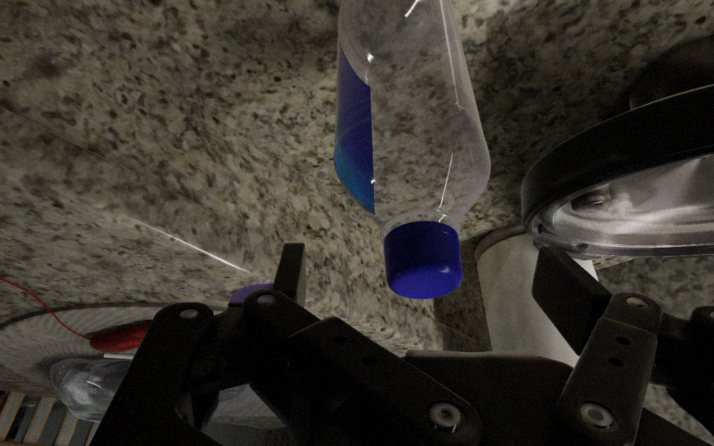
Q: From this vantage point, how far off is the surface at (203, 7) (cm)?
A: 25.5 cm
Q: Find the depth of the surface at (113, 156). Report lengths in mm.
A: 252 mm
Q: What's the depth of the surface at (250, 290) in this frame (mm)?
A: 126 mm
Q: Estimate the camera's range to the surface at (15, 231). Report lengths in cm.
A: 24.1 cm
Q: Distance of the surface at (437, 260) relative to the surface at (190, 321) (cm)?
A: 8.5 cm
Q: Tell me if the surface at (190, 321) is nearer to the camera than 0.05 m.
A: No
